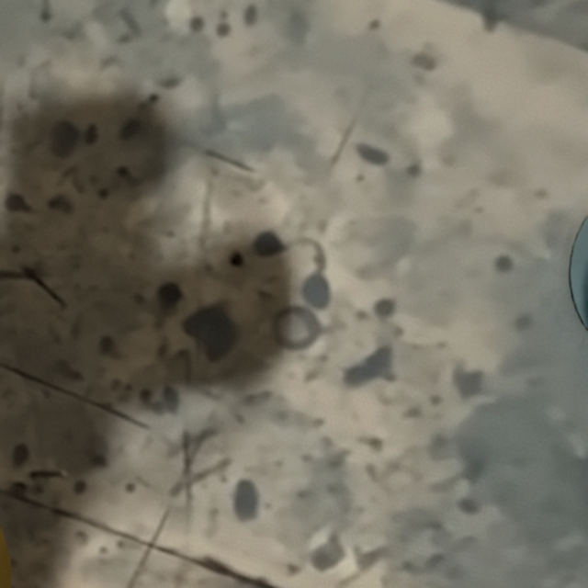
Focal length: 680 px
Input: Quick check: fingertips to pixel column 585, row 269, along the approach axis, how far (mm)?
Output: Approx. 251 millimetres
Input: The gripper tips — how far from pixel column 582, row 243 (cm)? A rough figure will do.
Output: Approx. 31 centimetres
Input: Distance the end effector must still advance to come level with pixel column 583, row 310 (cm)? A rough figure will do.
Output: Approx. 24 centimetres
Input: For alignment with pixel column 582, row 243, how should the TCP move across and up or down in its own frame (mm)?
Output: 143 millimetres right, 81 millimetres down
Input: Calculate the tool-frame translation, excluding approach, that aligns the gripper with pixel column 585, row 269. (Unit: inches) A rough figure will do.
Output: 6 inches right, 4 inches down
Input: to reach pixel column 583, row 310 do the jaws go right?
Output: Yes
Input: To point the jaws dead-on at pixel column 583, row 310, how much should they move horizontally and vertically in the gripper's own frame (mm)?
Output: 144 millimetres right, 113 millimetres down
